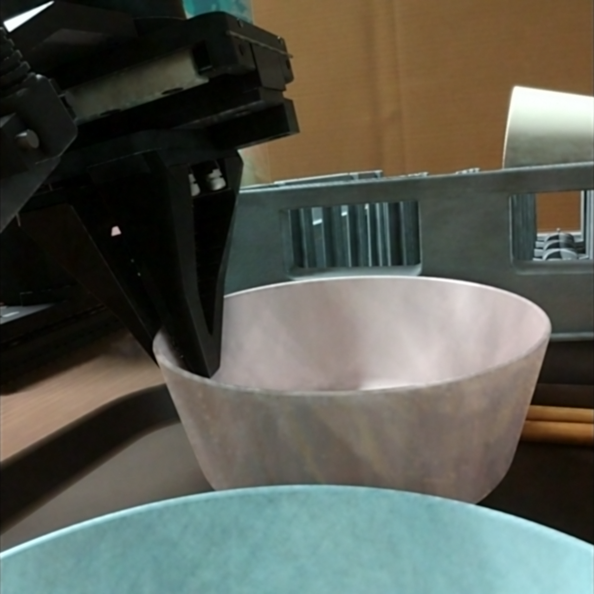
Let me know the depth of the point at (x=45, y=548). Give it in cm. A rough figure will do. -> Approximately 10 centimetres
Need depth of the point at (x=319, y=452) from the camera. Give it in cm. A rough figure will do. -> Approximately 15 centimetres
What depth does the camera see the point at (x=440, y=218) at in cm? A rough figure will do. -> Approximately 26 centimetres
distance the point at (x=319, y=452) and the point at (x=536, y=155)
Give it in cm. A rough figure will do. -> Approximately 46 centimetres
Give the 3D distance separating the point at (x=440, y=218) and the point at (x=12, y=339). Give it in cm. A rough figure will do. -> Approximately 28 centimetres
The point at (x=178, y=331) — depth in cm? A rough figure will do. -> Approximately 20 centimetres
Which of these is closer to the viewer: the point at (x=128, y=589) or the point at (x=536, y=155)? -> The point at (x=128, y=589)
